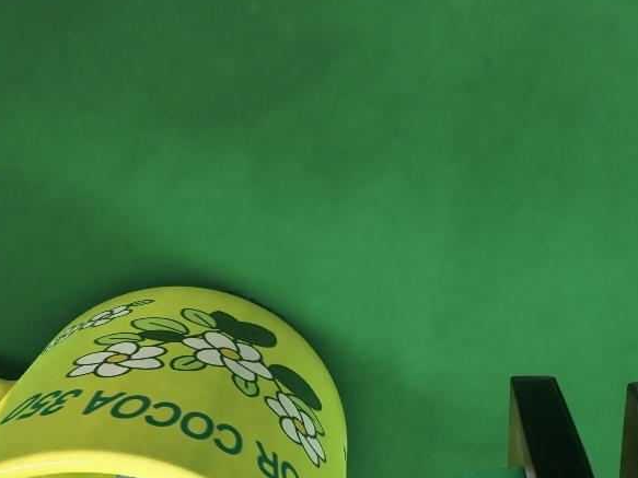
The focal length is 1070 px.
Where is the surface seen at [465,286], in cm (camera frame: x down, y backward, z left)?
(1.2, -26.5, -3.6)

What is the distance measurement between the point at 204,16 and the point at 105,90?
0.03 meters

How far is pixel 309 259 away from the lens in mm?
266

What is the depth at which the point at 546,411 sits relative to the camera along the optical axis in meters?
0.15

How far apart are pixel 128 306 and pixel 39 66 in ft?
0.20

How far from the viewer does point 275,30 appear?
0.25 meters

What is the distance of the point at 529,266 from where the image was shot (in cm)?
26.5

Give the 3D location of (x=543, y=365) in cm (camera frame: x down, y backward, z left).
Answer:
(3.3, -27.2, -5.7)

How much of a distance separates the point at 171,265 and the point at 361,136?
5.7 centimetres

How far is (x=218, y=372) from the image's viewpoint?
0.723ft

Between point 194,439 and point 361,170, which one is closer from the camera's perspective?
point 194,439

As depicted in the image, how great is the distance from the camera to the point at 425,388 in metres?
0.27

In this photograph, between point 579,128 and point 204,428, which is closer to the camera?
point 204,428

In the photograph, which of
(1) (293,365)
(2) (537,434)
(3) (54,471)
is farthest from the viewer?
(1) (293,365)

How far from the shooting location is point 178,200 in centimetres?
26.4

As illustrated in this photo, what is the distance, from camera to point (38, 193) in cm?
26.4

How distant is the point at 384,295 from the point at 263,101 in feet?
0.18

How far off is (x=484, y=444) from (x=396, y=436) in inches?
0.91

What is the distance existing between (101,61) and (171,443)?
4.21 inches

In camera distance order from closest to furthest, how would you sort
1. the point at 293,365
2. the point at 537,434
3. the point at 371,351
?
1. the point at 537,434
2. the point at 293,365
3. the point at 371,351

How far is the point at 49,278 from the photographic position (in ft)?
0.89

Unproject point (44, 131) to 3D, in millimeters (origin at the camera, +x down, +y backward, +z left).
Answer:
(-26, -261, 65)
